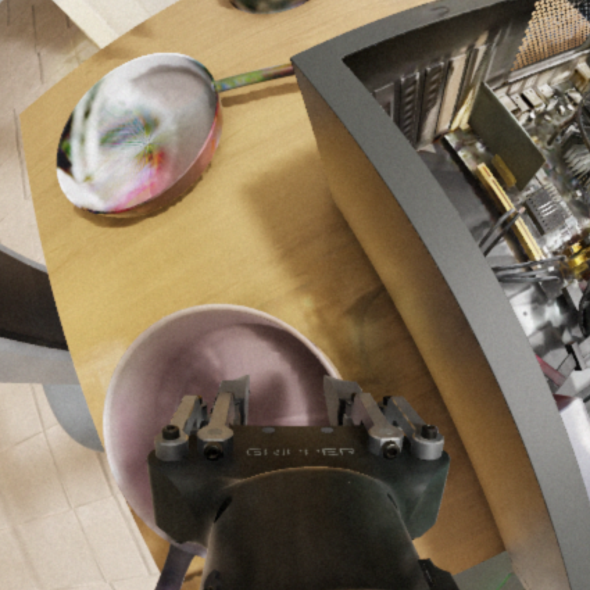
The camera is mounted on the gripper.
**Tell me the distance from the viewpoint to the spot at pixel (417, 282).**
around 20.8 cm

**Tell me the distance from the viewpoint to the pan @ (161, 150).**
around 40.5 cm

**Tell me the distance from the viewpoint to the spot at pixel (206, 4).**
around 43.9 cm

**Tell me the distance from the viewpoint to the spot at pixel (103, 174).**
around 41.6 cm

